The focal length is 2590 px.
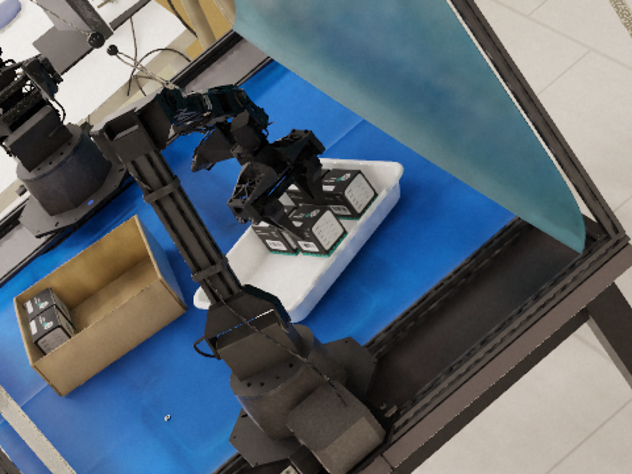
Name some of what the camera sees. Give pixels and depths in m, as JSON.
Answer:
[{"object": "black box", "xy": [49, 295], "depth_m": 3.801}, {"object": "brown cardboard box", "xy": [132, 303], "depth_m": 3.635}]

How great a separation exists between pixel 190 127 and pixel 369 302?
1.087 feet

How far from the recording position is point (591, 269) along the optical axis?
10.452 ft

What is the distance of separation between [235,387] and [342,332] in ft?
0.788

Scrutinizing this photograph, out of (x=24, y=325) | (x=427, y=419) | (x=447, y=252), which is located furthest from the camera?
(x=24, y=325)

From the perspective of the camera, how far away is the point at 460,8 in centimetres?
300.2

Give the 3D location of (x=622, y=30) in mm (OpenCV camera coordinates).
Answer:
(602, -405, 5092)

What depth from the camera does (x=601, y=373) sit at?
14.122ft

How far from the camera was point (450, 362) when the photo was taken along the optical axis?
321.4cm

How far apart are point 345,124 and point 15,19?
1.239 meters

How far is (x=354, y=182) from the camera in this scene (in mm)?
3566

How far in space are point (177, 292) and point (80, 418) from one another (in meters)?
0.224

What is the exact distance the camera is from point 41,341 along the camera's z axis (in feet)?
12.223

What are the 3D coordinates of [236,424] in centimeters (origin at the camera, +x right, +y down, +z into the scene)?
(-10.1, 23.8, 329.2)

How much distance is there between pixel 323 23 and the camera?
3738 millimetres

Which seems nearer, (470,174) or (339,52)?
(470,174)

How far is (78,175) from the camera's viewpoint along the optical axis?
3.980 meters

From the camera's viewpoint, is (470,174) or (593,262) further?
(470,174)
